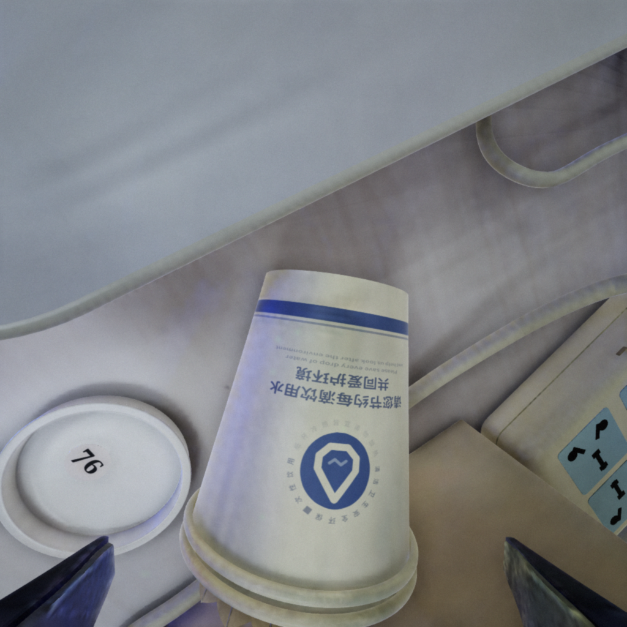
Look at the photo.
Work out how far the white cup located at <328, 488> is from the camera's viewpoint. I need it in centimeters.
8.9cm.

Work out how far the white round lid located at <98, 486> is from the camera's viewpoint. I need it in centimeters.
14.2cm.

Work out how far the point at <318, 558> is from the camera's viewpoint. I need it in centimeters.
8.6cm.

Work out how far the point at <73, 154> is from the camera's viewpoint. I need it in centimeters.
7.0cm.

